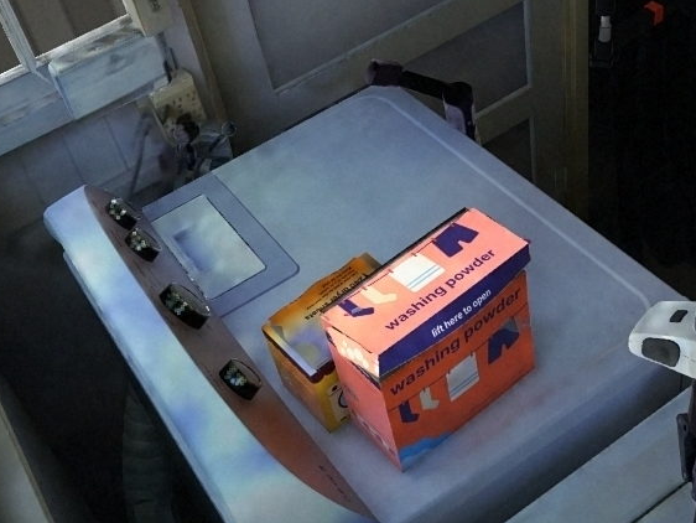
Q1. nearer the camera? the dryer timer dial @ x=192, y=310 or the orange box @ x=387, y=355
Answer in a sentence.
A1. The orange box is closer.

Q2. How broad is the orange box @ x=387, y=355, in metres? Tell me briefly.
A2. About 0.264 meters, judging by the image.

